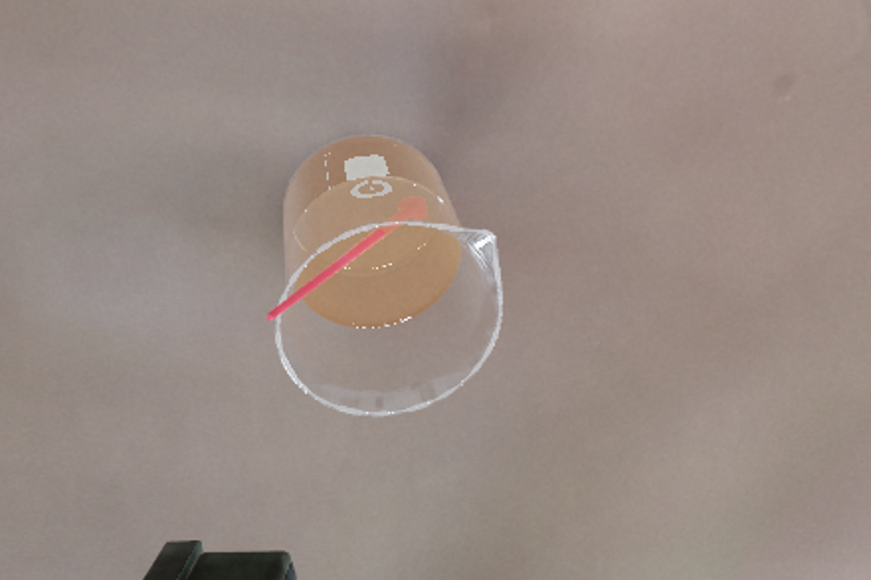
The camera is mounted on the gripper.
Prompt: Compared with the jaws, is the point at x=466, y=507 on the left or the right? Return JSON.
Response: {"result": "left"}

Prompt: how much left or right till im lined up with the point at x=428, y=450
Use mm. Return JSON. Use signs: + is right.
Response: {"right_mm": -71}

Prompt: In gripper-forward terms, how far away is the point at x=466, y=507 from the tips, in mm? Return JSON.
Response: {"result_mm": 318}

